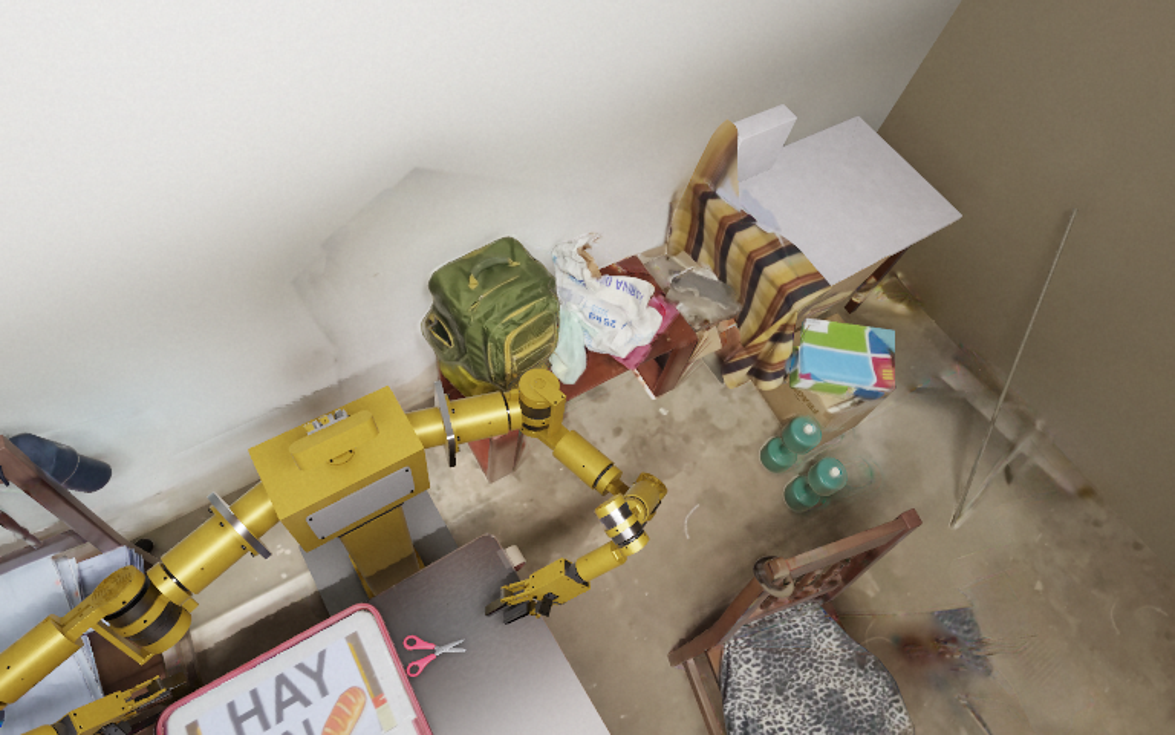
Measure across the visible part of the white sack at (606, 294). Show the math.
Real size ≈ 38.3 cm
Endpoints: (575, 242), (637, 345)
Size in the image = √((637 - 575)² + (345 - 242)²) = 120 px
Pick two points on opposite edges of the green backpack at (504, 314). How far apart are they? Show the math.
Real size ≈ 40.5 cm
Endpoints: (433, 350), (555, 289)
Size in the image = √((555 - 433)² + (350 - 289)²) = 136 px
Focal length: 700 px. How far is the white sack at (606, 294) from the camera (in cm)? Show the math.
Distance from the camera = focal length · real size / size in the image = 700 · 38.3 / 120 = 223.4 cm
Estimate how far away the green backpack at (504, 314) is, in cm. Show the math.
Distance from the camera = focal length · real size / size in the image = 700 · 40.5 / 136 = 208.5 cm
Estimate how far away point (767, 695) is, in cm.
182.5
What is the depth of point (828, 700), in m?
1.841
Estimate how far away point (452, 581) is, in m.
1.586
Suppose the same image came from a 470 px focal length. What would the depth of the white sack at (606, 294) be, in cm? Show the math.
Distance from the camera = focal length · real size / size in the image = 470 · 38.3 / 120 = 150.0 cm
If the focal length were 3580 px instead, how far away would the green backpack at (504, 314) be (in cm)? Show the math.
Distance from the camera = focal length · real size / size in the image = 3580 · 40.5 / 136 = 1066.1 cm
